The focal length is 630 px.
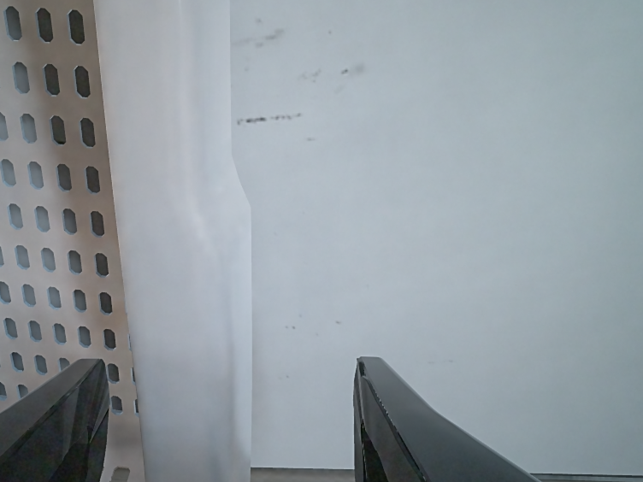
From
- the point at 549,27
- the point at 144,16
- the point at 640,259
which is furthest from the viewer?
the point at 640,259

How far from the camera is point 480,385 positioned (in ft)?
0.760

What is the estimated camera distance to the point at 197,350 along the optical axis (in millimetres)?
100

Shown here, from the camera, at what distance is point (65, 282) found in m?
0.215

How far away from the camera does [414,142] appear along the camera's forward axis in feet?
0.629

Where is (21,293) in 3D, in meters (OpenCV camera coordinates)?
(-0.107, 0.019, 0.219)

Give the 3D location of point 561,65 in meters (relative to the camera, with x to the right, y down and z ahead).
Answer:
(0.066, -0.048, 0.179)

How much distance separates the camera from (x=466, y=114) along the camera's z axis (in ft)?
0.613

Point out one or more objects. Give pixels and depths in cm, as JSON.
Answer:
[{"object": "white plastic basket", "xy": [175, 199], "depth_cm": 8.8}]

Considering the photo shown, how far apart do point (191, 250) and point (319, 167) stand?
0.110m

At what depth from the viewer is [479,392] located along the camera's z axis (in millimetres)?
233

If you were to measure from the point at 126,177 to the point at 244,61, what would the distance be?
106 mm

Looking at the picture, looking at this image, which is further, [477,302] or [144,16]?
[477,302]

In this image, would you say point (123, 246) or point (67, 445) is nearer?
point (123, 246)

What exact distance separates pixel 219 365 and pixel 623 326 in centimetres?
16.2

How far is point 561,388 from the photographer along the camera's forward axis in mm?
229

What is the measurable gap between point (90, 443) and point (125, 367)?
4.17 inches

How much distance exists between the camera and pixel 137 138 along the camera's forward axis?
0.276 ft
